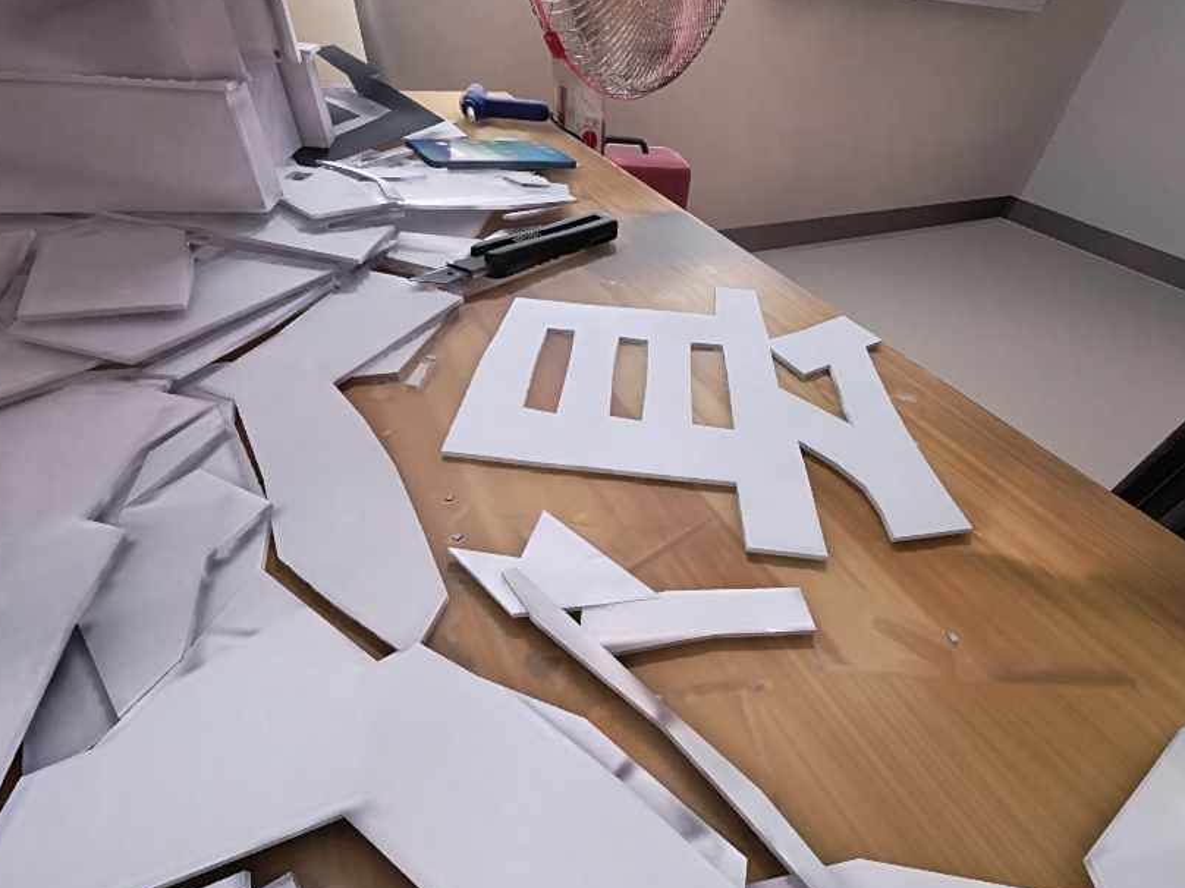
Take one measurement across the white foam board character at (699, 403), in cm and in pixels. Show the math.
Real size ≈ 26.6 cm
Edge pixels: (492, 338), (938, 478)
Size in pixels = sqrt((938 - 492)^2 + (478 - 338)^2) = 467 px
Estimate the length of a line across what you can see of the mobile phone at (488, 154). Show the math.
Real size ≈ 16.4 cm
Edge pixels: (413, 154), (566, 154)
Size in pixels = 566 - 413 = 153 px
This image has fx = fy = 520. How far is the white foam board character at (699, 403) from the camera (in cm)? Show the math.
Depth = focal length * real size / size in pixels = 520 * 26.6 / 467 = 29.6 cm
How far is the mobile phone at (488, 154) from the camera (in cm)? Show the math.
Depth = focal length * real size / size in pixels = 520 * 16.4 / 153 = 55.7 cm
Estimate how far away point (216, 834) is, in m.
0.135
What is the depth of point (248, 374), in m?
0.276
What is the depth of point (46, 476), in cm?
21.2
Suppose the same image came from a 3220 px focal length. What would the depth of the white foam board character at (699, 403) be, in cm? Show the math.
Depth = focal length * real size / size in pixels = 3220 * 26.6 / 467 = 183.4 cm
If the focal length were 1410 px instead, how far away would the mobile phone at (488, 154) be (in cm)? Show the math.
Depth = focal length * real size / size in pixels = 1410 * 16.4 / 153 = 151.1 cm
